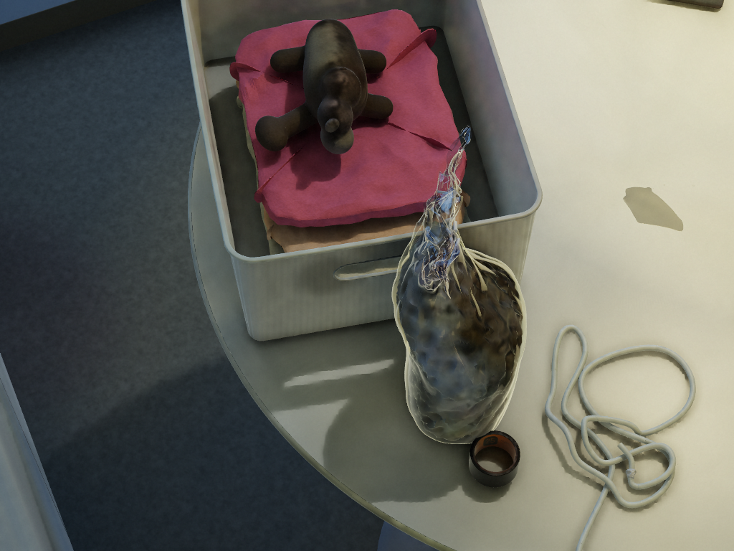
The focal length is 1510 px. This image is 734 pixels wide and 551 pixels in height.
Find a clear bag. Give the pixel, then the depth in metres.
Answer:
(454, 369), 1.301 metres

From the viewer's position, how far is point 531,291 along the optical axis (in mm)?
1490

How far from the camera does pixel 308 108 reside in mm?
1474

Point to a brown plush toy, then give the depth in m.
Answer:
(329, 91), 1.433 m

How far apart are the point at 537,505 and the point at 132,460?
135.8 centimetres

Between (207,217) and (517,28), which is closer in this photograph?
(207,217)

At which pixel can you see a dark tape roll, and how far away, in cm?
(482,443), 138.7 cm

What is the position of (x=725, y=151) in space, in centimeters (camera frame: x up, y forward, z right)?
(13.0, 158.1, 37.6)

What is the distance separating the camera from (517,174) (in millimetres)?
1424

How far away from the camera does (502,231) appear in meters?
1.365

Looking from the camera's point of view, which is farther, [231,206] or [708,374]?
[231,206]

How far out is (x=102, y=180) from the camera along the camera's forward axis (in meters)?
2.927

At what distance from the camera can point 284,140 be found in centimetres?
146.5

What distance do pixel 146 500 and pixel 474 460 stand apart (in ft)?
4.274

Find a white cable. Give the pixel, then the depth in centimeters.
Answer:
(639, 438), 139.1 centimeters

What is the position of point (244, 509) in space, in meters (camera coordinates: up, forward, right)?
(-0.396, 2.548, -0.207)

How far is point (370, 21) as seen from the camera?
158.2cm

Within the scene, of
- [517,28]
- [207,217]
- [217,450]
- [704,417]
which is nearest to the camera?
[704,417]

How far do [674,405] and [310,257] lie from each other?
377 mm

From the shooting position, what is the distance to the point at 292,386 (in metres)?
1.435

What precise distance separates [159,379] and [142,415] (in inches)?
2.99
